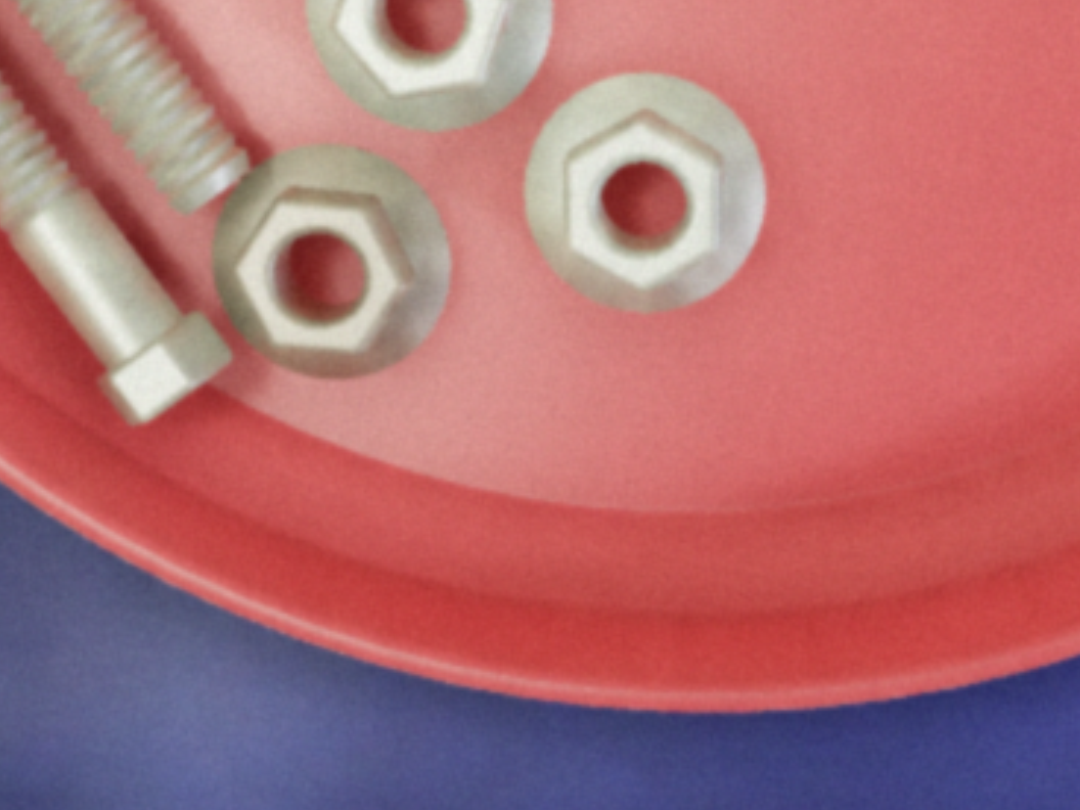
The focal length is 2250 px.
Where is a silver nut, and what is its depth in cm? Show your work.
Position in the image: (576, 212)
Edge pixels: (560, 108), (730, 278)
Apparent span = sqrt((730 - 560)^2 + (278 - 108)^2) = 240 px
Real span: about 1.4 cm
Distance from the camera = focal length * real span / apparent span = 2250 * 1.4 / 240 = 13.1 cm
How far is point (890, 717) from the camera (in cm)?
14.4
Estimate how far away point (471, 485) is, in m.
0.14
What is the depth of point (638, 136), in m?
0.12
